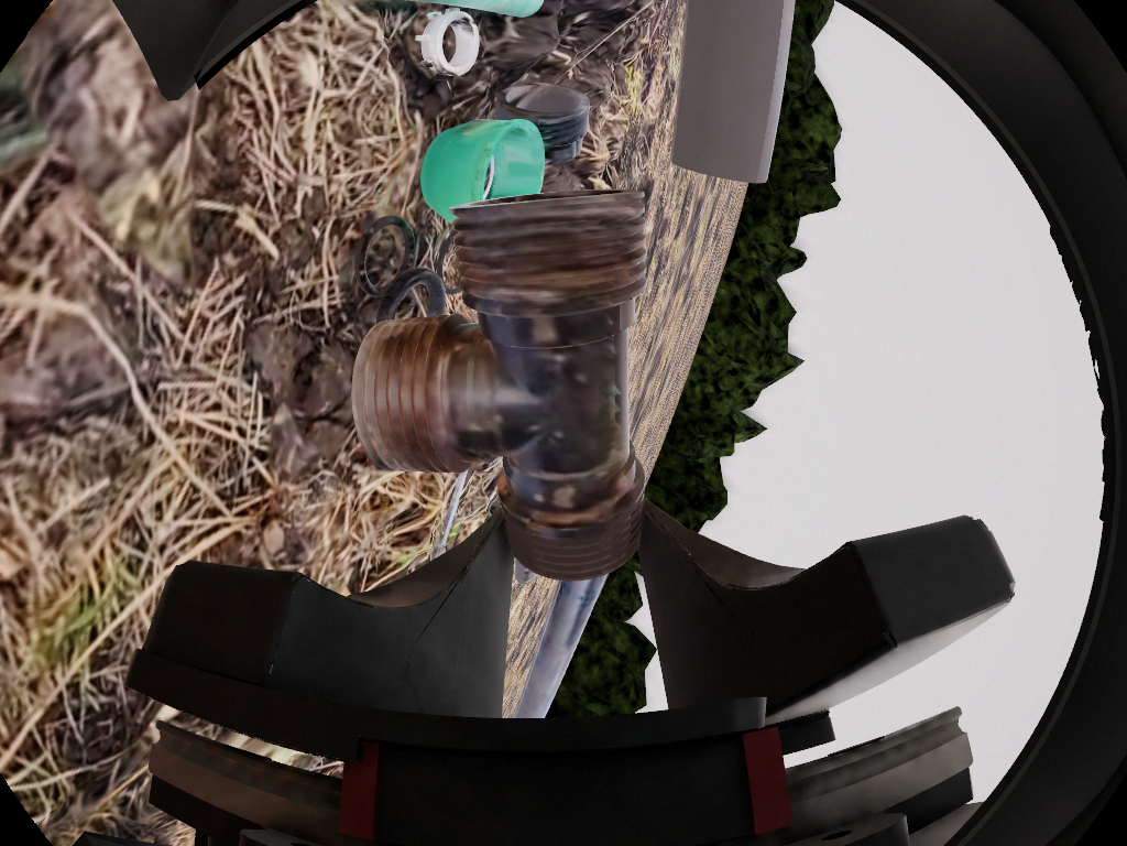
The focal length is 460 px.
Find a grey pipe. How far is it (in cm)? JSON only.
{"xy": [729, 145], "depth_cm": 8.8}
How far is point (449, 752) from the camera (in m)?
0.026
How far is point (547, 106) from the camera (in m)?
0.248
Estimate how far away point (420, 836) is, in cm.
2.1
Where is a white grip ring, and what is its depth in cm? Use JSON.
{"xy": [460, 63], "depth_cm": 17.6}
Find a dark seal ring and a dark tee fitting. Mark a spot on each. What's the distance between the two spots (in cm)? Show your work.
Dark seal ring: at (409, 274), depth ≈ 21.9 cm
Dark tee fitting: at (532, 379), depth ≈ 10.0 cm
Difference in the image plane ≈ 9.9 cm
Depth difference = 21.9 - 10.0 = 11.9 cm
Distance = sqrt(difference in the image plane^2 + depth difference^2) = sqrt(9.9^2 + 11.9^2) = 15.5 cm
